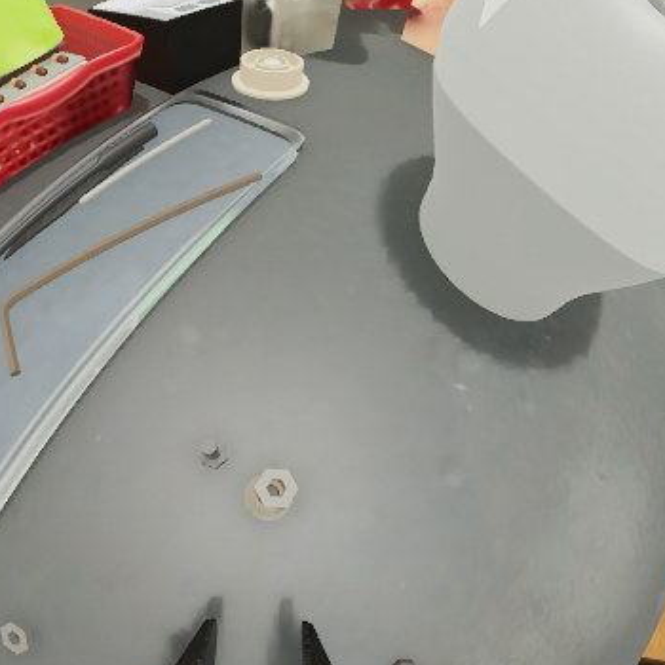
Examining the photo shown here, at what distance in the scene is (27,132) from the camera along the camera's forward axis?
5.58 inches

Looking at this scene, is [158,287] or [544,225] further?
[158,287]

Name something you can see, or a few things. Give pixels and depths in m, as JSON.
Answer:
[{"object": "clear tray", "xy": [73, 314], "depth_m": 0.129}, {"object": "rounded white container", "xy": [601, 63], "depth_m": 0.063}]

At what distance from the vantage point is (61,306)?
129 millimetres

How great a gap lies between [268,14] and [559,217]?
0.774 feet

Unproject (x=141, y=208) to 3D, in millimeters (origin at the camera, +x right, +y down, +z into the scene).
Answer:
(-86, -58, 157)

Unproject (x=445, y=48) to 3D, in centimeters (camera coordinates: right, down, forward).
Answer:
(4.1, -9.5, 10.3)

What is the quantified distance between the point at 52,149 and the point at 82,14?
0.381 ft

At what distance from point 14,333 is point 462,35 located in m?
0.194

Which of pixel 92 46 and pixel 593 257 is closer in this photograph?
pixel 593 257

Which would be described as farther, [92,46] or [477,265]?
[92,46]

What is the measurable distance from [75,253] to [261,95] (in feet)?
0.499

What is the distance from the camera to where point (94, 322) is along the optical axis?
13.0 centimetres

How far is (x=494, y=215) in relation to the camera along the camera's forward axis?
123mm

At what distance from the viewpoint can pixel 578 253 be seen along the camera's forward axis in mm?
107

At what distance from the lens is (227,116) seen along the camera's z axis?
0.197 meters

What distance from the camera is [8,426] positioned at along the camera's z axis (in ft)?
0.342

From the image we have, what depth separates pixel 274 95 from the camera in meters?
0.214
